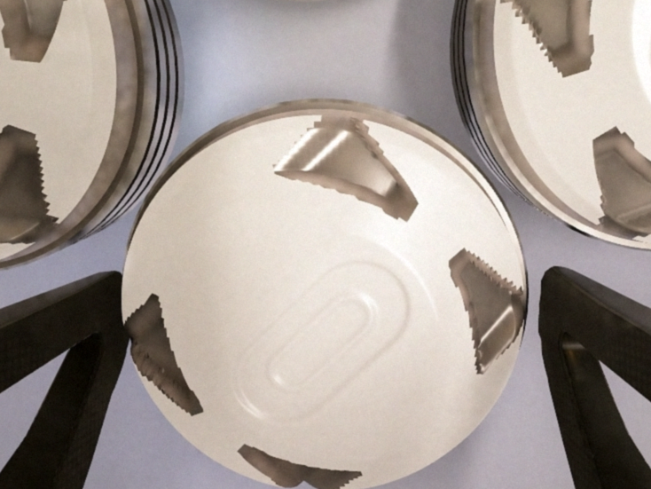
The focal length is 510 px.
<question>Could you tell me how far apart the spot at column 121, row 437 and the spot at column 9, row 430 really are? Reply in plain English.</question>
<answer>Straight line: 3.2 cm.</answer>
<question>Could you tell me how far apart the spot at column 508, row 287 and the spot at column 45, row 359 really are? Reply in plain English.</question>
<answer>Straight line: 8.2 cm.</answer>
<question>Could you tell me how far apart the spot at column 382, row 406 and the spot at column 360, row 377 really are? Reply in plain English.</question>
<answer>Straight line: 0.8 cm.</answer>
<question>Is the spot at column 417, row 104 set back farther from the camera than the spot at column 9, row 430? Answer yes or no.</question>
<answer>No.</answer>
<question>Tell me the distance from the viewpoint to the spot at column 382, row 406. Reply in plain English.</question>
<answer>Roughly 9.2 cm.</answer>
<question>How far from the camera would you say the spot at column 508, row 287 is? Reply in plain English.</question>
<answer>Its depth is about 9.2 cm.</answer>
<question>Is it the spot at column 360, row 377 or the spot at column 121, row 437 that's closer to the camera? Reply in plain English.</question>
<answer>the spot at column 360, row 377</answer>
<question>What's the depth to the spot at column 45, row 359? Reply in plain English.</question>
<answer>Estimated at 8.9 cm.</answer>
